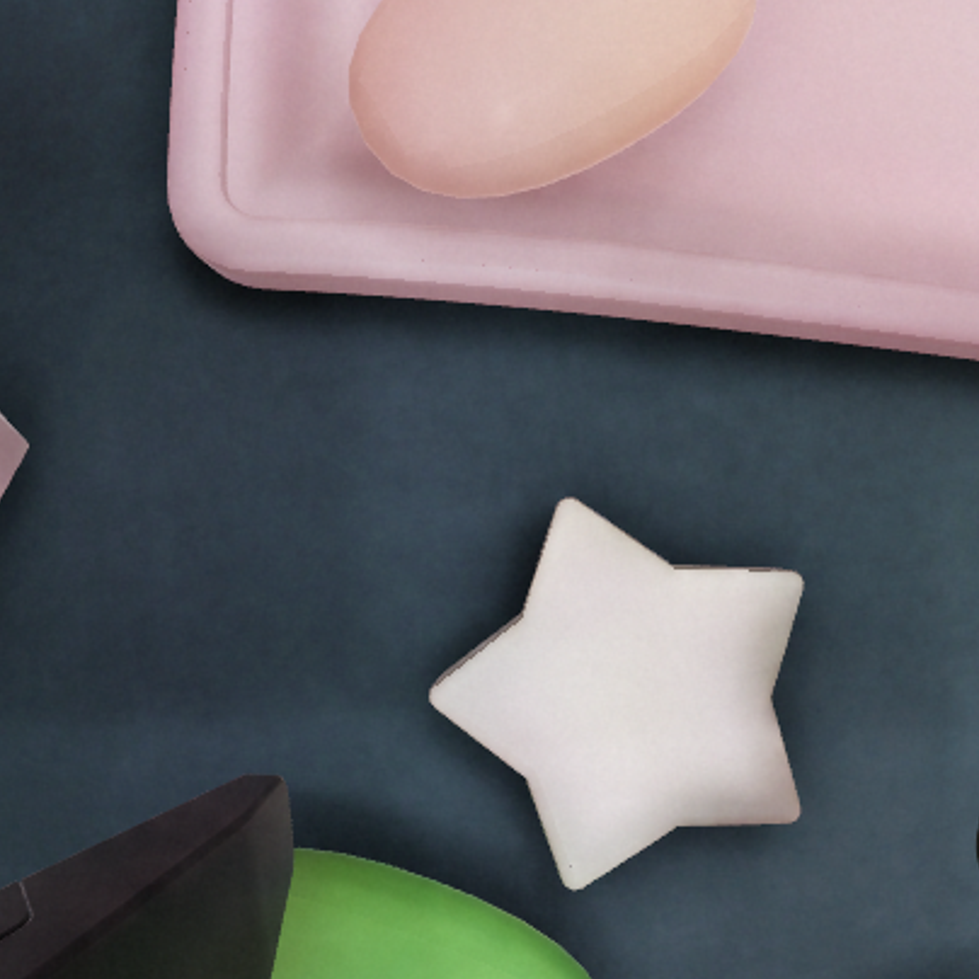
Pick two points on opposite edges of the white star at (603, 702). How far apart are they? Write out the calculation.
True size ≈ 4.7 cm
Edges: (463, 656), (789, 765)
Size in pixels = √((789 - 463)² + (765 - 656)²) = 344 px
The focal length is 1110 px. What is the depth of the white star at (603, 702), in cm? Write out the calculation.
Depth = focal length × true size / size in pixels = 1110 × 4.7 / 344 = 15.2 cm
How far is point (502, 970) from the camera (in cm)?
14.0
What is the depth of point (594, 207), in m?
0.151
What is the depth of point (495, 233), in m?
0.148
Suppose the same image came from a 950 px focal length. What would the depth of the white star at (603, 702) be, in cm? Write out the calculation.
Depth = focal length × true size / size in pixels = 950 × 4.7 / 344 = 13.0 cm
